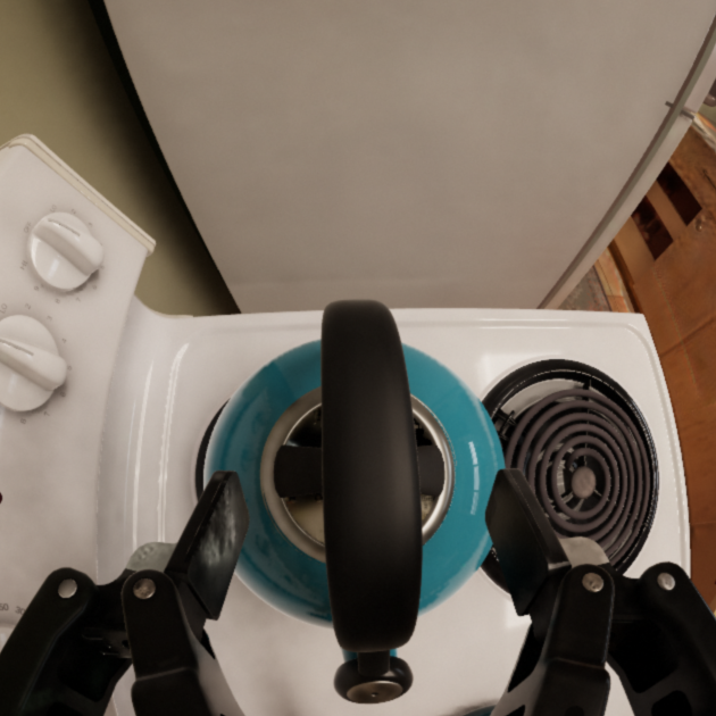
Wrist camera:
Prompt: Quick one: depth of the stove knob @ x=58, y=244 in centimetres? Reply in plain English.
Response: The stove knob @ x=58, y=244 lies at roughly 13.9 cm from the camera.

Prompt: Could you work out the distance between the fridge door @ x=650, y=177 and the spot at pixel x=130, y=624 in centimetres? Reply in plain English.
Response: The distance from the fridge door @ x=650, y=177 to the spot at pixel x=130, y=624 is 70.3 cm.

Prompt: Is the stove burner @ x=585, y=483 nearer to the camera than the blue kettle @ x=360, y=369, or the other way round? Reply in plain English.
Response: Out of the blue kettle @ x=360, y=369 and the stove burner @ x=585, y=483, closest to the camera is the blue kettle.

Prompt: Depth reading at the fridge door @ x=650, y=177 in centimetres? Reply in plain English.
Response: In camera coordinates, the fridge door @ x=650, y=177 has a depth of 38.1 cm.

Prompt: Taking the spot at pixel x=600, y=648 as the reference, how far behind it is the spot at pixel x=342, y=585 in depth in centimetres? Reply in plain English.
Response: With the spot at pixel x=600, y=648 set to zero depth, the spot at pixel x=342, y=585 sits at 4.9 cm.

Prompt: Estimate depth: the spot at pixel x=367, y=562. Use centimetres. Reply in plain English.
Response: The camera depth at the spot at pixel x=367, y=562 is 8.5 cm.

